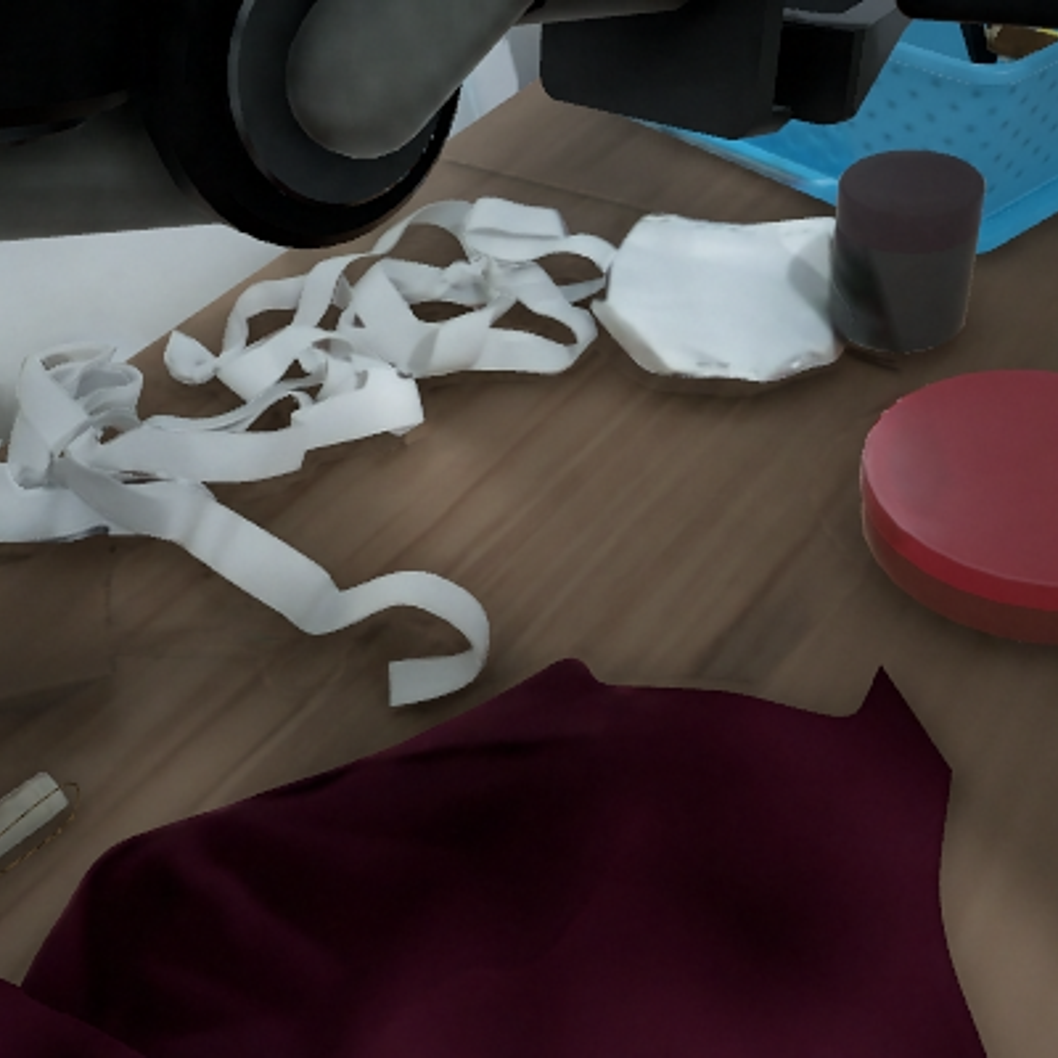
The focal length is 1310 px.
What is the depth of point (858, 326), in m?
0.514
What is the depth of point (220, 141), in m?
0.198
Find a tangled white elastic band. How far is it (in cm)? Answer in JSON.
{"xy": [11, 495], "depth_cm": 47.5}
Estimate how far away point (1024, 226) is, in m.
0.568
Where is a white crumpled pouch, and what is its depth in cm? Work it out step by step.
Pixel: (675, 316)
Edges: (606, 293), (843, 300)
Apparent size = √((843 - 606)² + (300 - 293)²) = 237 px
Physical size ≈ 9.4 cm
Depth = focal length × physical size / apparent size = 1310 × 9.4 / 237 = 52.0 cm
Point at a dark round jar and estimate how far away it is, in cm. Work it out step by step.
Pixel: (919, 284)
Edges: (835, 287), (970, 294)
Apparent size = √((970 - 835)² + (294 - 287)²) = 135 px
Physical size ≈ 5.1 cm
Depth = focal length × physical size / apparent size = 1310 × 5.1 / 135 = 49.5 cm
